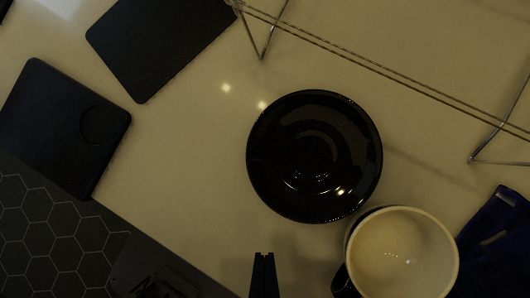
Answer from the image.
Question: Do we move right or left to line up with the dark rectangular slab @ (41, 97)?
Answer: Left

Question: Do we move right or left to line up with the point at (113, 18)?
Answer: Left

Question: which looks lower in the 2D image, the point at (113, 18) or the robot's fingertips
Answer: The robot's fingertips

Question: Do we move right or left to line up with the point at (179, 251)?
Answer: Left

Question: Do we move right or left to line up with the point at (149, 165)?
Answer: Left

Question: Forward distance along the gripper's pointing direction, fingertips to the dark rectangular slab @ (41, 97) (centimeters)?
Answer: 20.3 centimeters

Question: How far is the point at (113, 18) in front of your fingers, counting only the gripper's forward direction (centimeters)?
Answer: 21.7 centimeters

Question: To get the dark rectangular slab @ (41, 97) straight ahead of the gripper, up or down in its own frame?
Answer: Up

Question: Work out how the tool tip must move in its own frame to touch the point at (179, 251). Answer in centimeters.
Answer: 11.9 centimeters to the left / 7.8 centimeters down / 15.2 centimeters forward

